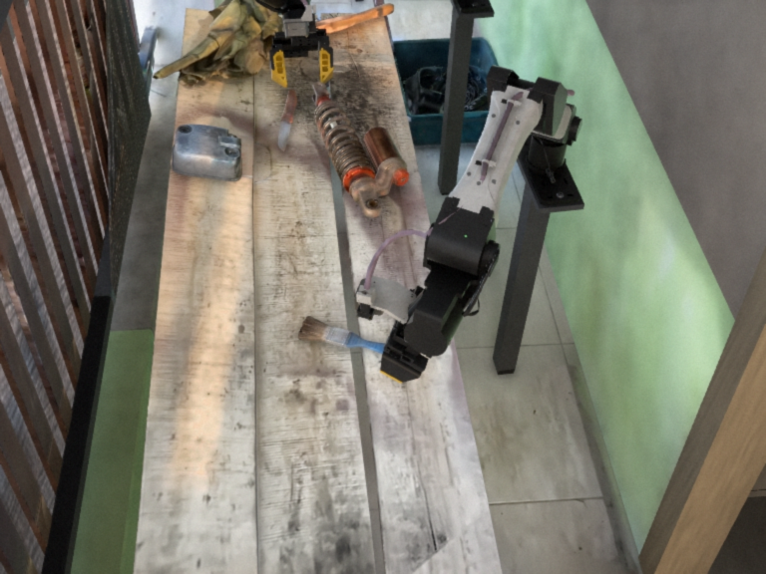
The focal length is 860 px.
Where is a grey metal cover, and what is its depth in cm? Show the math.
Location: (213, 146)
Opposite edges: (172, 147), (241, 156)
Apparent size = sqrt((241 - 172)^2 + (156 - 147)^2) = 70 px
True size ≈ 11.2 cm
Distance from the camera = focal length * true size / apparent size = 860 * 11.2 / 70 = 137.6 cm
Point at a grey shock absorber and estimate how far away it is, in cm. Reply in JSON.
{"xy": [366, 186], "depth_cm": 140.6}
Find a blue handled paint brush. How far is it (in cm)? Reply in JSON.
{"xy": [322, 334], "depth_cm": 124.5}
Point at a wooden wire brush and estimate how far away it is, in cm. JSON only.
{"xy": [386, 10], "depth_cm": 183.5}
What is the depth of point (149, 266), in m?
1.768
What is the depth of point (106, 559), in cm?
134.6
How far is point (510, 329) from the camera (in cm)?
181.8
